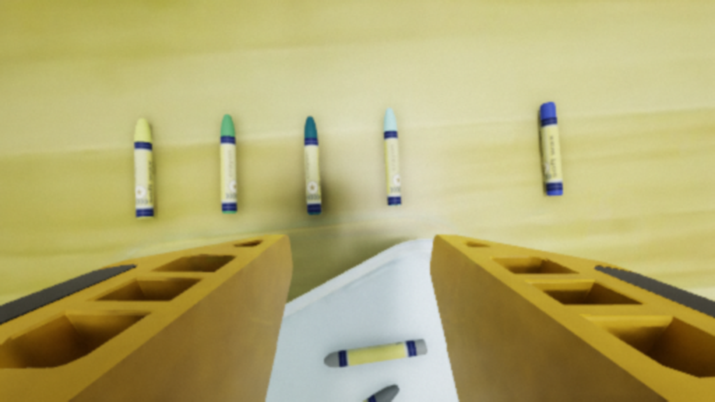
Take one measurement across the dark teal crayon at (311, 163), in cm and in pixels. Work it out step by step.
Actual span ≈ 7.2 cm
Opposite edges: (309, 116), (314, 214)
Apparent span = √((314 - 309)² + (214 - 116)²) = 98 px
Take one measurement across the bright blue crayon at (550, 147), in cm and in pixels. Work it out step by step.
Actual span ≈ 6.9 cm
Opposite edges: (547, 102), (555, 195)
Apparent span = √((555 - 547)² + (195 - 102)²) = 93 px
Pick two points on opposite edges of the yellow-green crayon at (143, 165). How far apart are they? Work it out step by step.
Actual span ≈ 7.1 cm
Opposite edges: (142, 118), (145, 217)
Apparent span = √((145 - 142)² + (217 - 118)²) = 99 px
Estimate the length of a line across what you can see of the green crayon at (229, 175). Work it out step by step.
Actual span ≈ 7.2 cm
Opposite edges: (229, 114), (229, 213)
Apparent span = 213 - 114 = 99 px
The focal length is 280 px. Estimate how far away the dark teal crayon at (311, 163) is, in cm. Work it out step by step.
Depth = focal length · actual span / apparent span = 280 · 7.2 / 98 = 20.6 cm
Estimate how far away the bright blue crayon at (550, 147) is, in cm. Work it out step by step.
Depth = focal length · actual span / apparent span = 280 · 6.9 / 93 = 20.8 cm
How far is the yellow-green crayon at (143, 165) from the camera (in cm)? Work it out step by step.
Depth = focal length · actual span / apparent span = 280 · 7.1 / 99 = 20.1 cm
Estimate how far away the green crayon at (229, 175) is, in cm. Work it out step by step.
Depth = focal length · actual span / apparent span = 280 · 7.2 / 99 = 20.4 cm
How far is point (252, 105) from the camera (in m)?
0.210
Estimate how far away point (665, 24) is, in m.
0.220
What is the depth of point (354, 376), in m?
0.201
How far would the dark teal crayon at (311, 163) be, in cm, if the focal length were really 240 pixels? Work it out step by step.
Depth = focal length · actual span / apparent span = 240 · 7.2 / 98 = 17.6 cm
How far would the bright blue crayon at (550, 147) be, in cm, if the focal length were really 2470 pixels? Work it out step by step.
Depth = focal length · actual span / apparent span = 2470 · 6.9 / 93 = 183.3 cm
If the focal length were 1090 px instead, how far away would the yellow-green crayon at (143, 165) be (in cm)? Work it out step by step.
Depth = focal length · actual span / apparent span = 1090 · 7.1 / 99 = 78.2 cm
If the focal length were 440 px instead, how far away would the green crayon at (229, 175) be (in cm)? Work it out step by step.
Depth = focal length · actual span / apparent span = 440 · 7.2 / 99 = 32.0 cm
